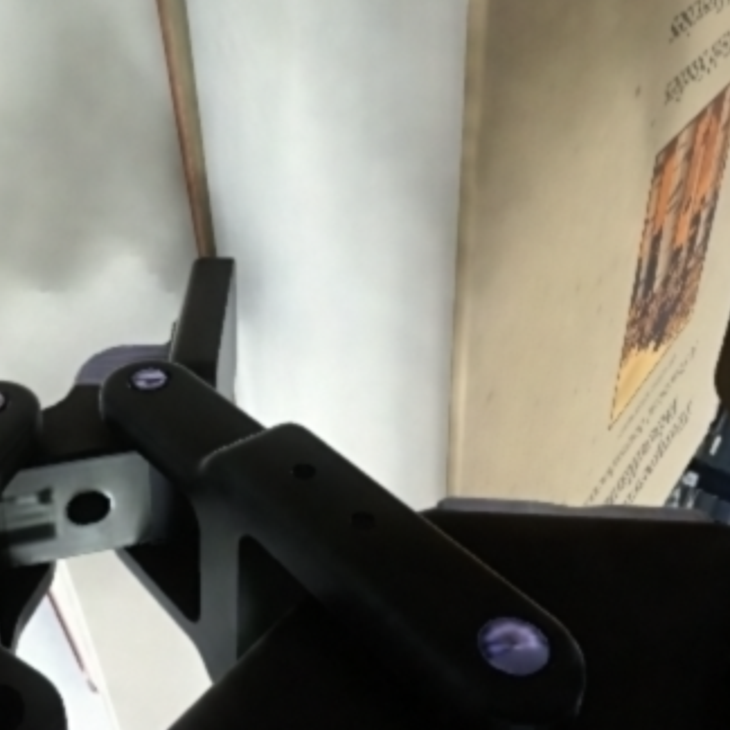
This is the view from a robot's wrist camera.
(1) What's the camera's distance to the point at (508,77), in cm? Digits only.
Solution: 10.7
(2) Give me the depth of the point at (246,598). In cm, please. Digits only.
Solution: 10.0
(3) Give me the depth of the point at (39,386). In cm, please. Digits only.
Solution: 14.2
(4) Work out which of the point at (154,591) and the point at (530,638) is closer to the camera.
Solution: point at (530,638)
(5) How far are the point at (154,591) and the point at (194,453) from each other, in cm? Digits only.
Solution: 2.6
(6) Range to the point at (194,453), in cm? Digits only.
Solution: 10.0
